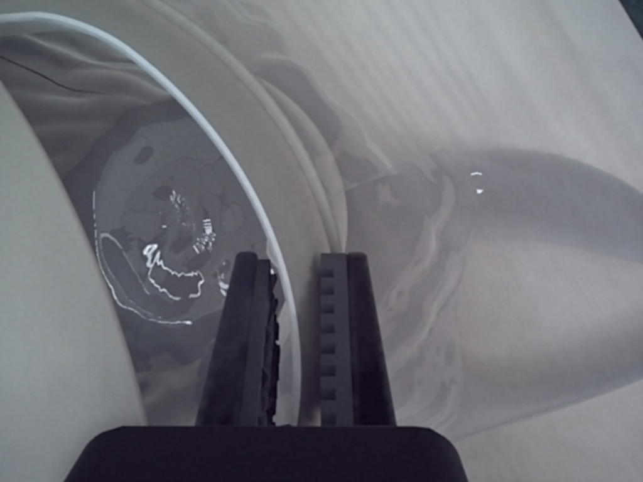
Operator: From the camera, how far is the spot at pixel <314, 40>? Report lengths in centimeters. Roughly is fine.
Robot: 27 centimeters from the camera.
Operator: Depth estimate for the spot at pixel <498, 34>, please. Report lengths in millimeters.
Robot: Depth: 261 millimeters.
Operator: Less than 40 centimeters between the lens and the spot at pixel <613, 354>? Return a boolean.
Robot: true
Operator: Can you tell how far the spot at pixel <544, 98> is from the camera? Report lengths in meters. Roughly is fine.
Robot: It's about 0.26 meters away.
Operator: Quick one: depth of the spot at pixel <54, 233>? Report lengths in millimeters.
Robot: Around 67 millimeters.
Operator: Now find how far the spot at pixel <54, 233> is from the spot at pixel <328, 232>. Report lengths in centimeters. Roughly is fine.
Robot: Around 8 centimeters.
